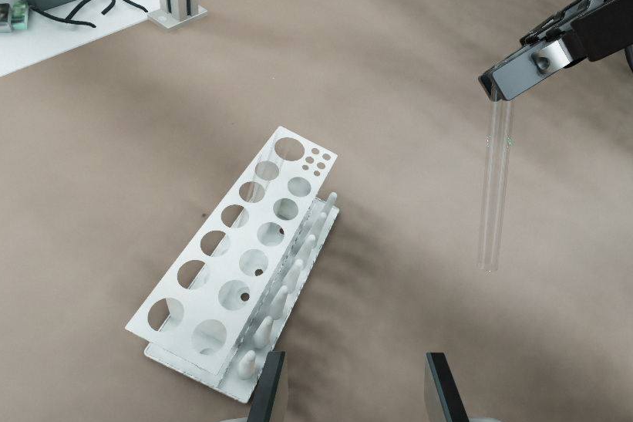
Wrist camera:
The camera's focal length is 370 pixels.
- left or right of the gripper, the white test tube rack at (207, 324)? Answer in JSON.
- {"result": "left"}
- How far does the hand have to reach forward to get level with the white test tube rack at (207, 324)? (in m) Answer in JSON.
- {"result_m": 0.153}
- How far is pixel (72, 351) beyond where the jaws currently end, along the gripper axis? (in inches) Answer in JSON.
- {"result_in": 5.8}
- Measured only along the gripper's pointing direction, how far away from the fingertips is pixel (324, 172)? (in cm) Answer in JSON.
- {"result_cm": 24.2}
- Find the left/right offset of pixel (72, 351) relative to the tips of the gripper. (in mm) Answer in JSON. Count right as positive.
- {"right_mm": -237}
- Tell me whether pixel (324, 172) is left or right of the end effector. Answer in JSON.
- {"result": "left"}
